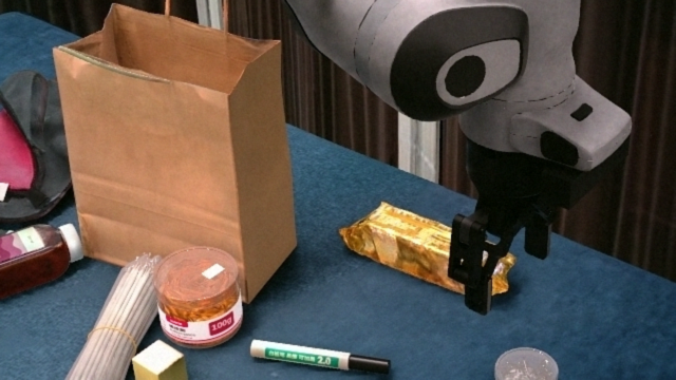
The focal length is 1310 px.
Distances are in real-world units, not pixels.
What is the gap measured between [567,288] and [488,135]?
391mm

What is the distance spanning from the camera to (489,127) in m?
0.99

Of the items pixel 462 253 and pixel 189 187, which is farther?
pixel 189 187

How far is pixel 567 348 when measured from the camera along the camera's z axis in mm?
1268

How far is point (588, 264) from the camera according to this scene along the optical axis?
1.37m

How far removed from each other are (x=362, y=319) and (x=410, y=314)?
0.158ft

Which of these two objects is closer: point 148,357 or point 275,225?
point 148,357

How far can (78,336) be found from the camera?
131.4 cm

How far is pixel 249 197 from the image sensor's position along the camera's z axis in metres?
1.29

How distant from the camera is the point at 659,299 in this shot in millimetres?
1320

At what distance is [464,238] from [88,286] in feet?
1.65

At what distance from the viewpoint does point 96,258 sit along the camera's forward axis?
1411 millimetres

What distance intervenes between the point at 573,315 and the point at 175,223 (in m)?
0.41

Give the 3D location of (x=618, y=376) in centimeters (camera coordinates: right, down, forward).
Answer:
(26.4, 17.6, 123.5)

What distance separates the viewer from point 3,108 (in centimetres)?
160.7

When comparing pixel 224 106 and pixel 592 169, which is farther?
pixel 224 106

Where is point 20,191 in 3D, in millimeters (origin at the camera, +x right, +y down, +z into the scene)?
(-363, 2, 1500)

